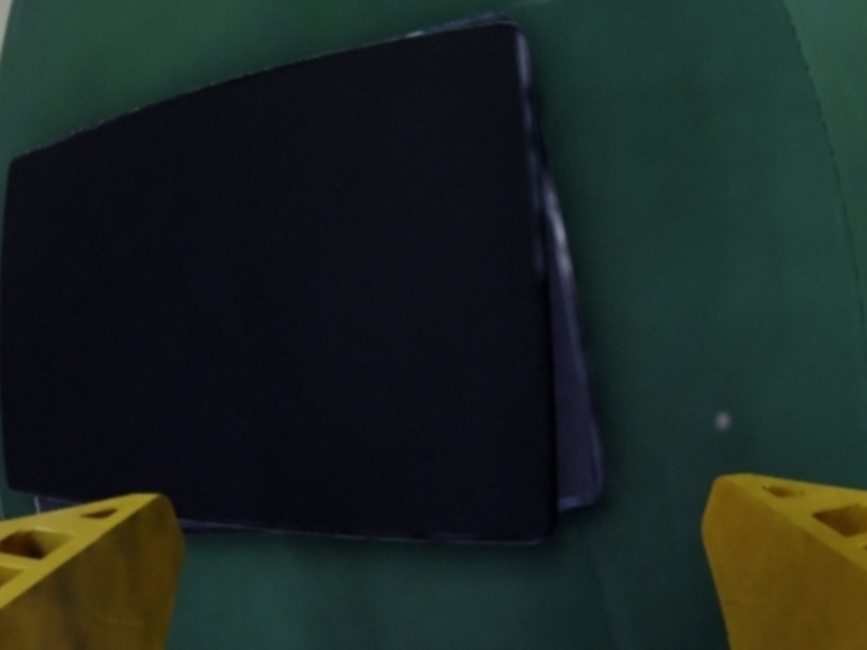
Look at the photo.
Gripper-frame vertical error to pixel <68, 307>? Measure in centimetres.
down by 1.0
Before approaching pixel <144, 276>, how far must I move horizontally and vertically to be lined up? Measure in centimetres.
left by 10.2 / up by 0.3
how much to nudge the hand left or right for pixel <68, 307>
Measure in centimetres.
left by 14.4
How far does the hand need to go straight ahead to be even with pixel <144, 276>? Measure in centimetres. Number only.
11.0
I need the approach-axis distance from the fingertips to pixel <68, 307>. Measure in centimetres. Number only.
11.6
